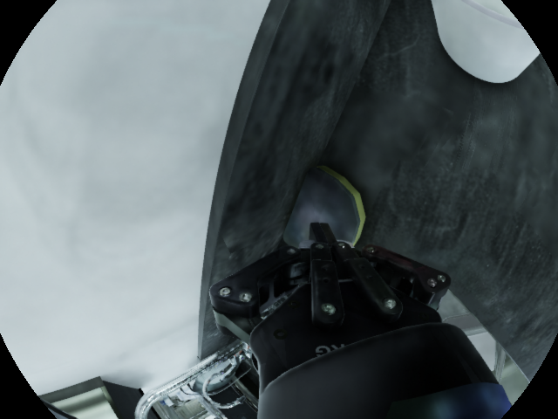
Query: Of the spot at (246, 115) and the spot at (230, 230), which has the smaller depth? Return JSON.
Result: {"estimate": "spot at (246, 115)"}
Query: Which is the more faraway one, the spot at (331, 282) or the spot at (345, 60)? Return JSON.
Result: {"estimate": "spot at (345, 60)"}
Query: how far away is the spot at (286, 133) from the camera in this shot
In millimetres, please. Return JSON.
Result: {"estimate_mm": 139}
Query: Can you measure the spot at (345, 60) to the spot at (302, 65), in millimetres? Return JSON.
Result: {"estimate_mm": 48}
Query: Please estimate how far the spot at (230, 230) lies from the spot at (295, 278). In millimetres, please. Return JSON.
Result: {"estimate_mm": 72}
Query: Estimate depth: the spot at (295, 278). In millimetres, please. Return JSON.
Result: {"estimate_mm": 122}
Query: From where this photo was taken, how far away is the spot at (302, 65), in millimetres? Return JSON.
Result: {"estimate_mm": 104}
